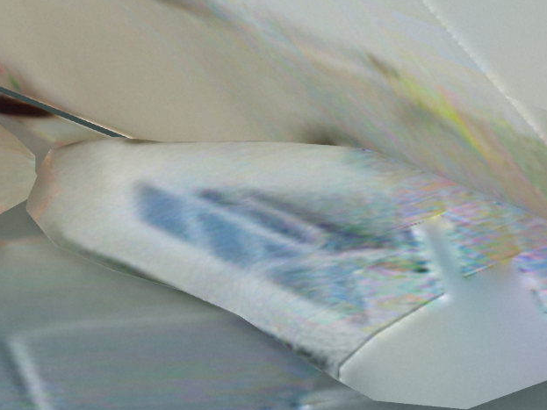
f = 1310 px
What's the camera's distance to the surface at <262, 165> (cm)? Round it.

74 cm.

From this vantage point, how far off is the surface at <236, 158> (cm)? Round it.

74 cm.

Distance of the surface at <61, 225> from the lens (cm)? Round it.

72 cm.

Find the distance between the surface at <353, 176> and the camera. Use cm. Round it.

74 cm.

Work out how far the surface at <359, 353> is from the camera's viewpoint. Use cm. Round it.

68 cm.

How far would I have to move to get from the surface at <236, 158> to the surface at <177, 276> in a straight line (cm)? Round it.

8 cm.

